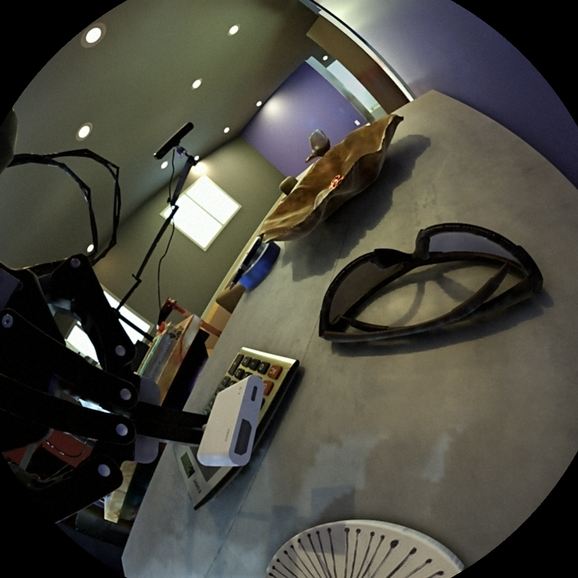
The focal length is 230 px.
- How far do you reckon the white adapter seen at (241, 420) is from the dark pen seen at (245, 262)? [centimeters]
- 33.8 centimetres
- How far off is the black sunglasses seen at (467, 247) from whoever took this picture? [centimeters]
- 9.9 centimetres
- Please identify which of the dark pen seen at (245, 262) and the wooden bowl seen at (294, 221) is nearest the camera.
- the wooden bowl
- Find the distance between the spot at pixel (161, 411) and the camera. [centimeters]
- 7.7 centimetres
- How far off is the spot at pixel (274, 408) from whoever took this picture? [centimeters]
- 14.5 centimetres
- I need the actual distance from the black sunglasses seen at (467, 247) to the wooden bowl seen at (294, 221), not the on-screen one. [centimeters]
- 26.1 centimetres
- quick q: the spot at pixel (428, 325) farther from cam than the white adapter seen at (241, 420)? Answer yes or no.
- yes
- Tell me the distance between the camera and the spot at pixel (493, 348). [centimeters]
- 7.0 centimetres
